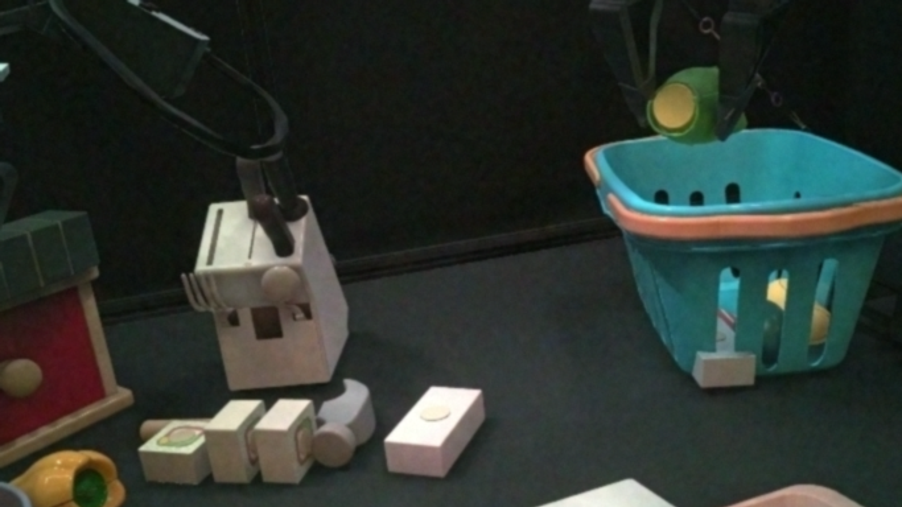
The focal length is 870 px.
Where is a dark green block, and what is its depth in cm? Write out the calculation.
Pixel: (12, 255)
Edges: (8, 231), (25, 293)
Size in the image = √((25 − 8)² + (293 − 231)²) = 64 px
Physical size ≈ 3.9 cm
Distance from the camera = focal length × physical size ÷ size in the image = 870 × 3.9 ÷ 64 = 53.0 cm
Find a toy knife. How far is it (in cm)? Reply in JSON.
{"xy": [280, 230], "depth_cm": 55.3}
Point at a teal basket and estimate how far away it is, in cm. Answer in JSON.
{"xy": [666, 271], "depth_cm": 55.1}
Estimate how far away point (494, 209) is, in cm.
89.9
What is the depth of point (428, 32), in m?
0.826
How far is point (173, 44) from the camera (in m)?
0.307
